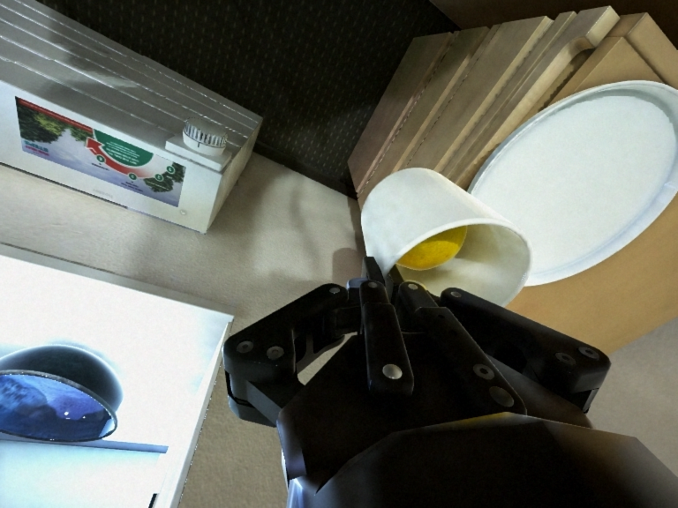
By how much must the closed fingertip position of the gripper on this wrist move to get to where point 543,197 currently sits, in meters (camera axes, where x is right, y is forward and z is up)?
(0.227, 0.158, 0.079)

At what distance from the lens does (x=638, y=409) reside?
1.811 ft

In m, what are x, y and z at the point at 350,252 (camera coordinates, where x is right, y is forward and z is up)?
(0.030, 0.691, 0.003)

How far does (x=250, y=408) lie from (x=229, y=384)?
0.037 ft

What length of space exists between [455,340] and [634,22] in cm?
36.5

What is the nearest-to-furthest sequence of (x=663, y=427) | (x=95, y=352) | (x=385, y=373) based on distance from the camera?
1. (x=385, y=373)
2. (x=95, y=352)
3. (x=663, y=427)

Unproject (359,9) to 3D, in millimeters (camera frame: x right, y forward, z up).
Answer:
(59, 762, 691)

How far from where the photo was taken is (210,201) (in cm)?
44.4

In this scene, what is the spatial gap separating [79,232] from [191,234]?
0.455 ft

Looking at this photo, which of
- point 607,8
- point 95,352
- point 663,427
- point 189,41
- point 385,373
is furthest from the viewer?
point 189,41

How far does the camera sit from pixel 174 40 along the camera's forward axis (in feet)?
2.541

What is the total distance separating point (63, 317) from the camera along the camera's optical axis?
0.350m

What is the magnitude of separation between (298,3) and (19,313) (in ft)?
3.006

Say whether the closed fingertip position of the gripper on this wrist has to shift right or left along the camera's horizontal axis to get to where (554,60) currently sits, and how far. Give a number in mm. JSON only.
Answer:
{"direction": "right", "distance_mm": 203}

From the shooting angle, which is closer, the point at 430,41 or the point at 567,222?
the point at 567,222

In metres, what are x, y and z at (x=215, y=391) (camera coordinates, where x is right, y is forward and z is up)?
(-0.139, 0.305, -0.155)

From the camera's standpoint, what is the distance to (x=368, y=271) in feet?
0.486

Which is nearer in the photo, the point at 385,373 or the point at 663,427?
the point at 385,373

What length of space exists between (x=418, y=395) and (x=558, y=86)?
0.393 m

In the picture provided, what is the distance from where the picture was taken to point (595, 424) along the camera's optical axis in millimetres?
601

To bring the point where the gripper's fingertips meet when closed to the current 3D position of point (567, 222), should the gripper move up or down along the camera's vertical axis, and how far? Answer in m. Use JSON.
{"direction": "up", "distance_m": 0.052}

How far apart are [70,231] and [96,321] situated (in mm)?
128

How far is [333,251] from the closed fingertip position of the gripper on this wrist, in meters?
0.480

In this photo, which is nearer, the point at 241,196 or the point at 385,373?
the point at 385,373

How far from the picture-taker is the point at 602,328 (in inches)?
20.69

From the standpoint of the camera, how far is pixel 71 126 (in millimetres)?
364

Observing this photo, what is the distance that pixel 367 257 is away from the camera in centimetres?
16.4
